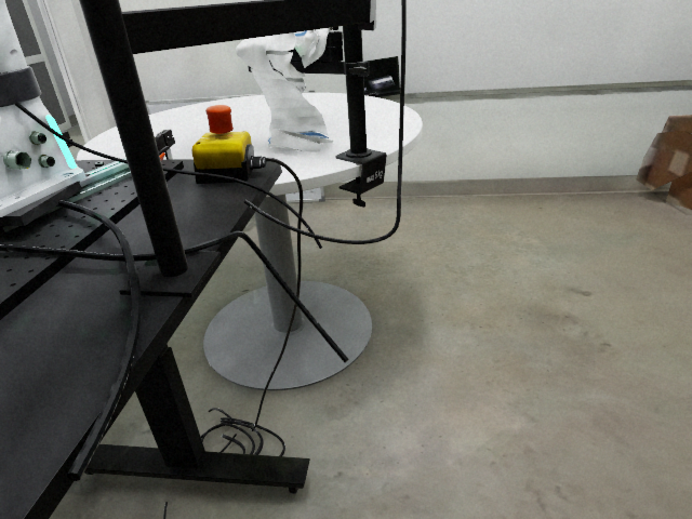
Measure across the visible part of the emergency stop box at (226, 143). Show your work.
Physical span ≈ 9.9 cm
Edges: (194, 168), (245, 130)
Apparent span = sqrt((245 - 194)^2 + (168 - 130)^2) = 64 px
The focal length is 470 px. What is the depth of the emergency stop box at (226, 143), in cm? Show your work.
Depth = focal length * physical span / apparent span = 470 * 9.9 / 64 = 72.7 cm
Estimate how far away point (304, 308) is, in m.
0.607
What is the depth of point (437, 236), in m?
2.177
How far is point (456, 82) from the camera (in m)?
2.252
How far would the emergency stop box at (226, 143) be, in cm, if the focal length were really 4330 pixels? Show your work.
Depth = focal length * physical span / apparent span = 4330 * 9.9 / 64 = 669.8 cm
